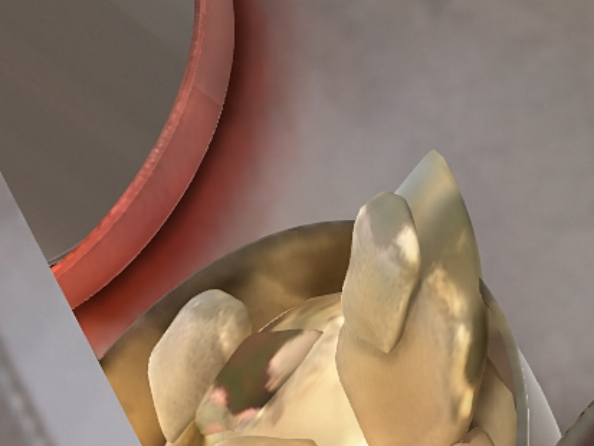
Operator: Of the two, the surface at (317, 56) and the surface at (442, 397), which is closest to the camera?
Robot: The surface at (442, 397).
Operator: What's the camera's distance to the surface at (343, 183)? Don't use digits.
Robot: One hundred forty-four centimetres.
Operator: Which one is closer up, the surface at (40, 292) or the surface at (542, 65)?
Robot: The surface at (40, 292).
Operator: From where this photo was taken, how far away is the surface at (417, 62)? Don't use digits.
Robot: One hundred forty-four centimetres.
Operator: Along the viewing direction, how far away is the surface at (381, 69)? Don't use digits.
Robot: One hundred forty-five centimetres.
